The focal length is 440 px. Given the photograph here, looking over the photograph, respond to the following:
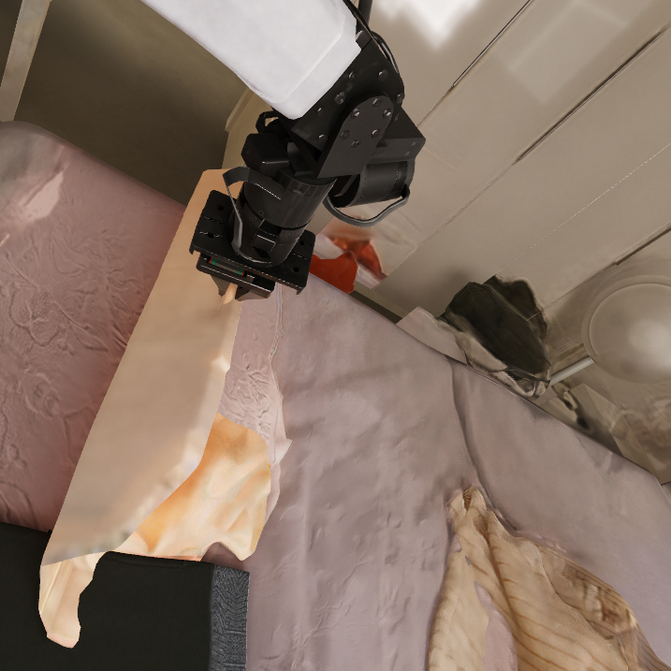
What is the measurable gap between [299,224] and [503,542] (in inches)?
25.53

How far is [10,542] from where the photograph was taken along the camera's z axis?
1.057 ft

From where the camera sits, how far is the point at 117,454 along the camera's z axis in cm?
31.9

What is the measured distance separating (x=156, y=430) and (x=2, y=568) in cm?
14.1

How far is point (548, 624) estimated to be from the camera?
0.63 metres

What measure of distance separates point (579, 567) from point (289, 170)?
87.3cm

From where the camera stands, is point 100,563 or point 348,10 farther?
point 100,563

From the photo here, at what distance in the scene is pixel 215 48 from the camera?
0.18 meters

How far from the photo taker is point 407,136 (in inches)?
12.43

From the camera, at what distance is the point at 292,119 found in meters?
0.23

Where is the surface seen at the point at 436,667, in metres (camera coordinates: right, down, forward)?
(0.120, 0.396, 0.518)

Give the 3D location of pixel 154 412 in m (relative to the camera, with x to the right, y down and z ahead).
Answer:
(-0.142, 0.060, 0.342)

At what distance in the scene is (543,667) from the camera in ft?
1.98

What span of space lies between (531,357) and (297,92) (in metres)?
1.60

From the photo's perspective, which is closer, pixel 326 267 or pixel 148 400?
pixel 148 400

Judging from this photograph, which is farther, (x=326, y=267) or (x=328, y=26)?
(x=326, y=267)

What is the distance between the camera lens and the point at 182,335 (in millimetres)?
404
